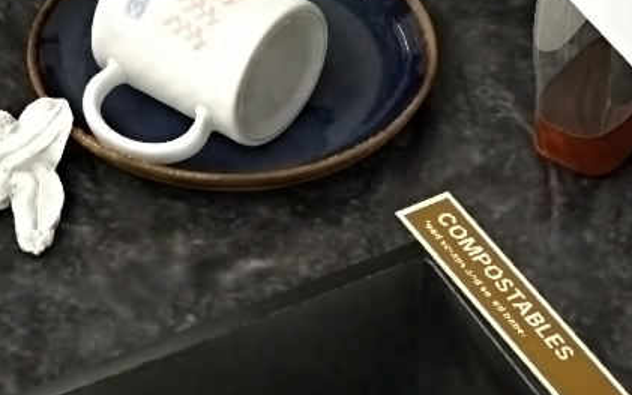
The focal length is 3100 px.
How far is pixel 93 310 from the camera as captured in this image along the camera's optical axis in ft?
5.062

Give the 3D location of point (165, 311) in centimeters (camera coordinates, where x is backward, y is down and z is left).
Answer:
(-154.2, 5.7, 7.5)

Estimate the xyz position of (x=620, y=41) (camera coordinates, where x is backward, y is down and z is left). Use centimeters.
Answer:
(-98.5, -4.9, -9.6)

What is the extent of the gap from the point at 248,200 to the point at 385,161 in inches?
3.02

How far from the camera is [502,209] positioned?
159.6 cm

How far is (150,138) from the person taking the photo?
63.92 inches

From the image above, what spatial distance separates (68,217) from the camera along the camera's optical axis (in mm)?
1591

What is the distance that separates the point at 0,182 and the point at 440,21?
0.273 m

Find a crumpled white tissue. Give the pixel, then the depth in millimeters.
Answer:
[41,135], 1587 millimeters

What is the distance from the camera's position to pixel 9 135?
1590mm

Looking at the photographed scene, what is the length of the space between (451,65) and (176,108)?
0.161m

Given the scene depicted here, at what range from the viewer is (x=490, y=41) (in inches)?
66.59

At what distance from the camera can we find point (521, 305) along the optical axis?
1545mm

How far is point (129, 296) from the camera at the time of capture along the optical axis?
1550 mm

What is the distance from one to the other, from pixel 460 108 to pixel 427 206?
3.07 inches

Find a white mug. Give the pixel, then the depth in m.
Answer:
[167, 18], 1.585 m
